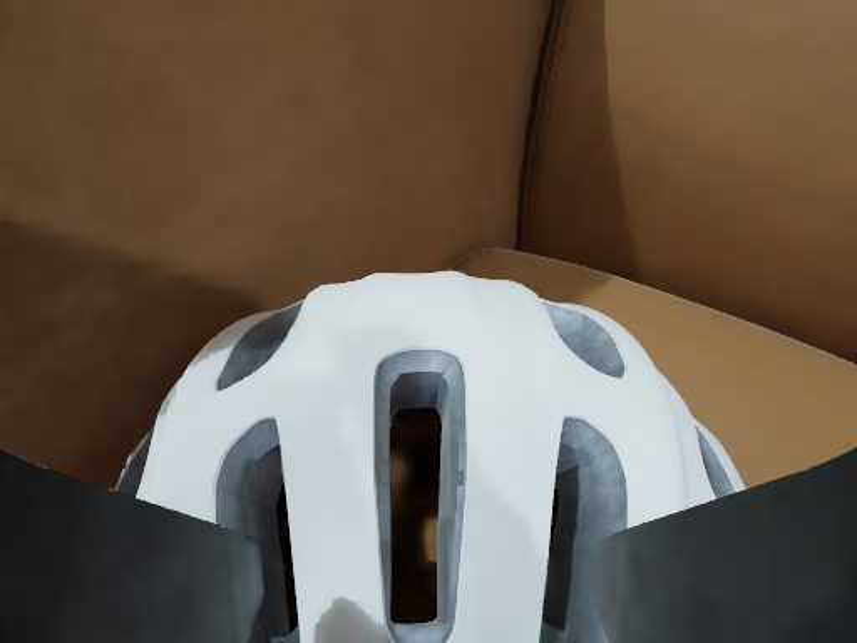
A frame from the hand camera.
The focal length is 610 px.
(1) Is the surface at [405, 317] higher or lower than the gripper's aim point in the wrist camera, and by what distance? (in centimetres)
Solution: 2cm up
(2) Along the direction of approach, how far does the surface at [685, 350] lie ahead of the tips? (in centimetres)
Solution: 24cm
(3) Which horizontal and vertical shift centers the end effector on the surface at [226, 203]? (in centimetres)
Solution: 8cm to the left / 5cm up
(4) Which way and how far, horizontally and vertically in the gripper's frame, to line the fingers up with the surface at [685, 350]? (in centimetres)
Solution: 15cm to the right / 5cm down
